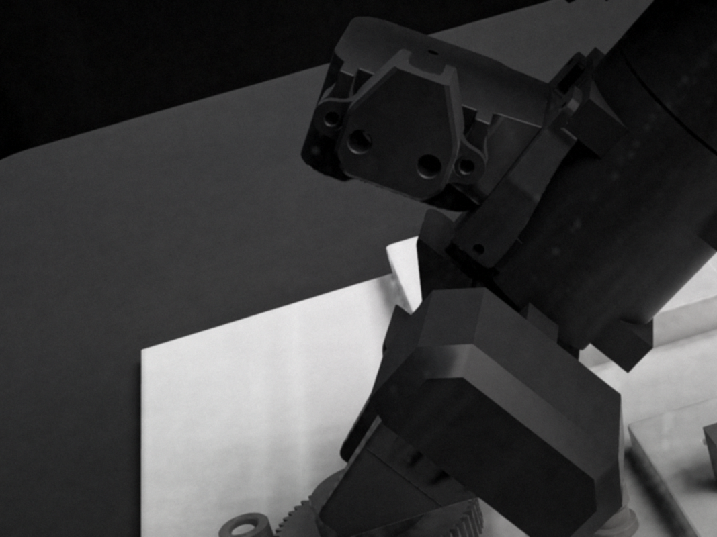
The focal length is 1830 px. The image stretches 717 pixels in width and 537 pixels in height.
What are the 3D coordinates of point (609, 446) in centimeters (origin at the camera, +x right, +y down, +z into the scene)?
(5.8, 4.1, 42.5)

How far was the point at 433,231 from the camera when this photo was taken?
54.3 centimetres

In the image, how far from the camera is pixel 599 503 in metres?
0.423

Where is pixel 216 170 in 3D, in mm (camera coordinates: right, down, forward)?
(-80, -55, 1024)

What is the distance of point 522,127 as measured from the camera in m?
0.467

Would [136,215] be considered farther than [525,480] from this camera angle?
Yes

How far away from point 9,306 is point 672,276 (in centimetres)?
49.4

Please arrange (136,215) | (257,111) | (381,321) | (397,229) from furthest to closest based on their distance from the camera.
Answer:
1. (257,111)
2. (136,215)
3. (397,229)
4. (381,321)

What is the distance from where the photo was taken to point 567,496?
42.3cm

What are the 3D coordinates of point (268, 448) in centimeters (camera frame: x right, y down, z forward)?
(-3.2, 6.4, 64.6)

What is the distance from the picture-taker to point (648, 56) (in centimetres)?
45.9

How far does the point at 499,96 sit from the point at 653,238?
5.5 cm

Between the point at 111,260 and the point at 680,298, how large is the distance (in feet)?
1.224

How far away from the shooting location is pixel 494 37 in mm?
1127

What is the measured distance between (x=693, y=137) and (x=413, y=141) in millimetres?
69

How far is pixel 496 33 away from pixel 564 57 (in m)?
0.102

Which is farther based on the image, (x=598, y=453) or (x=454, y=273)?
(x=454, y=273)

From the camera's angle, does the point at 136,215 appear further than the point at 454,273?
Yes

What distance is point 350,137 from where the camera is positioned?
17.90 inches

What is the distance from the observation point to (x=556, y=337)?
470 millimetres

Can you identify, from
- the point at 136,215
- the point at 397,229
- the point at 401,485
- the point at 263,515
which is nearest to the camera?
the point at 401,485

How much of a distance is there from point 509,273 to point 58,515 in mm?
250

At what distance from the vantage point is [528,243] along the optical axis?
474 millimetres
